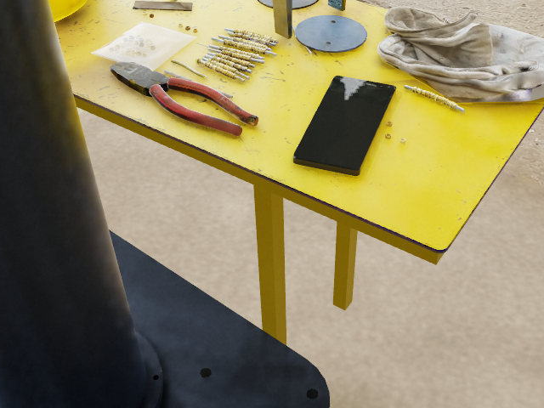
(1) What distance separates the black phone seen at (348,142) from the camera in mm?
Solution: 699
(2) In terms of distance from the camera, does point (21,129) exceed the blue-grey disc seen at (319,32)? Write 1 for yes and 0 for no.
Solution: 0
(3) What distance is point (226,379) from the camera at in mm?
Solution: 804
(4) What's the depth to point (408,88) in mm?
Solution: 772
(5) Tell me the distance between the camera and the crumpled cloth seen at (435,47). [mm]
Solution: 827
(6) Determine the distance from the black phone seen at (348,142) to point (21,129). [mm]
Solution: 329
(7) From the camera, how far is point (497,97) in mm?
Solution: 751
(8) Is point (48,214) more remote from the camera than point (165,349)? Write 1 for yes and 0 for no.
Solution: 0
